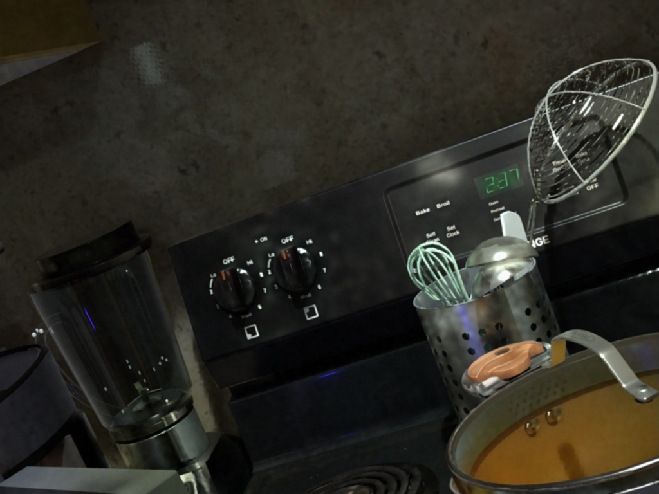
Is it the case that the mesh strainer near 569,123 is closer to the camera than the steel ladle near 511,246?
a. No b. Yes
a. No
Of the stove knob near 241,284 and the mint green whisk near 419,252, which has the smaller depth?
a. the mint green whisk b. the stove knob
a. the mint green whisk
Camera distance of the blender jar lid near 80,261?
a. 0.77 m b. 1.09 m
b. 1.09 m
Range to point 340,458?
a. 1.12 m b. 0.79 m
a. 1.12 m
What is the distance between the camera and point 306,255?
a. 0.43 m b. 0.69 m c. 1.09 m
c. 1.09 m
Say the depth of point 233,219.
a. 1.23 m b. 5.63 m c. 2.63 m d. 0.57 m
a. 1.23 m
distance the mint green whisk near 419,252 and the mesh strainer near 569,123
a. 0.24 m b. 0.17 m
a. 0.24 m
